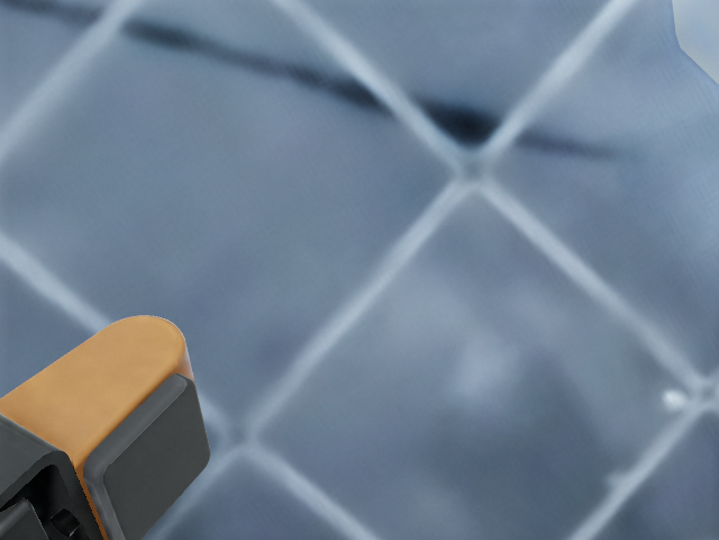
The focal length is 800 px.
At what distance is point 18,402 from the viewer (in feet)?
0.386

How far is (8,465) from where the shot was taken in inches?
4.04

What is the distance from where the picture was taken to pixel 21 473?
10.2cm

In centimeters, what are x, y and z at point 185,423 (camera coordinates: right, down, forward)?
(-2.7, 2.4, 12.5)

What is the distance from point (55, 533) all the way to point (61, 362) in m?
0.028

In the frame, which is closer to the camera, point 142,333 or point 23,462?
point 23,462

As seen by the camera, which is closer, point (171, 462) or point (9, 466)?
point (9, 466)

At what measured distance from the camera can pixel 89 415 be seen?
11.5 centimetres

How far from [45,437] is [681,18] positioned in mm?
208

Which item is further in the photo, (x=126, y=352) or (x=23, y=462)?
(x=126, y=352)

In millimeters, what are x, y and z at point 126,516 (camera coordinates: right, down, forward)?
(-35, 37, 120)

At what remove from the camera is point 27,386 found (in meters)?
0.120

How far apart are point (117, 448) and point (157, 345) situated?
0.73 inches

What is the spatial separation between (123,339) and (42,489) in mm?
25

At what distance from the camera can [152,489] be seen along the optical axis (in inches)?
4.85

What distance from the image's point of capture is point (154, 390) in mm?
121

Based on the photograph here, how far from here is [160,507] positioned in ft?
0.417

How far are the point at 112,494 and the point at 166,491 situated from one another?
0.014m

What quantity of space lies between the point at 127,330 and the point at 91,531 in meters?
0.031

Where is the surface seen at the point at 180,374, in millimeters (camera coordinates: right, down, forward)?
(-28, 16, 124)

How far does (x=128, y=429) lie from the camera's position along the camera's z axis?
0.115 metres
